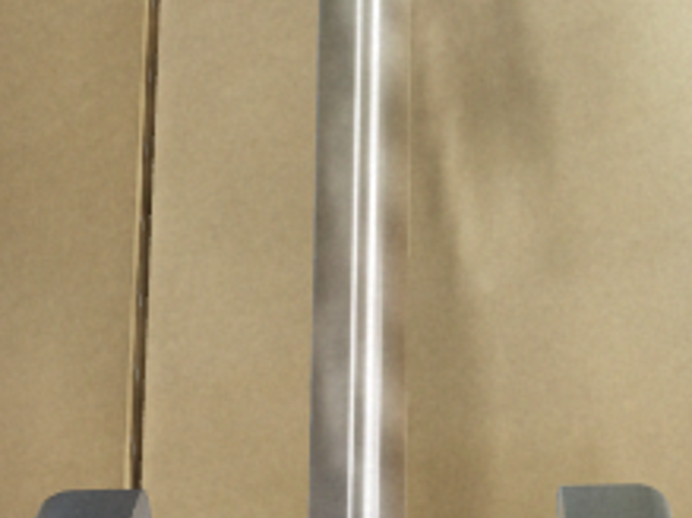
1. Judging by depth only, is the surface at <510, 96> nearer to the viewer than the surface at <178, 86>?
Yes.
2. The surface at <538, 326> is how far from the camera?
210 millimeters.
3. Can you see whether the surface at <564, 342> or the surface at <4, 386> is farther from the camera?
The farther one is the surface at <4, 386>.
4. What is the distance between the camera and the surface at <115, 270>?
271 millimeters.
